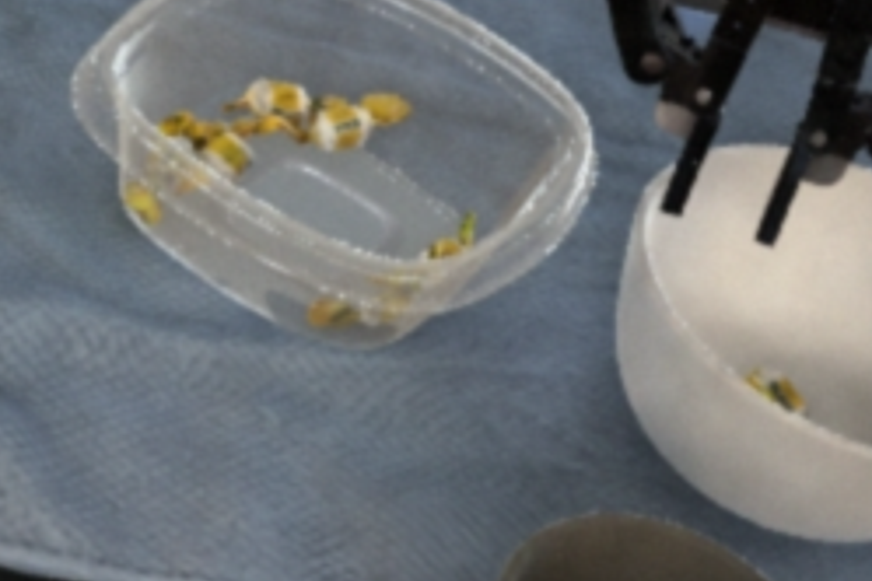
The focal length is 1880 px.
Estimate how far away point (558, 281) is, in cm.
73.3
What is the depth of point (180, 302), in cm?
67.4
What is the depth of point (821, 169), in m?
0.581
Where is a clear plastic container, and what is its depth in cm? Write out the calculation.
Pixel: (260, 8)
Edge pixels: (129, 10), (522, 272)
Apparent size = sqrt((522 - 129)^2 + (272 - 10)^2) = 472 px
Physical size: about 17.1 cm
Depth = focal length * physical size / apparent size = 1880 * 17.1 / 472 = 68.1 cm
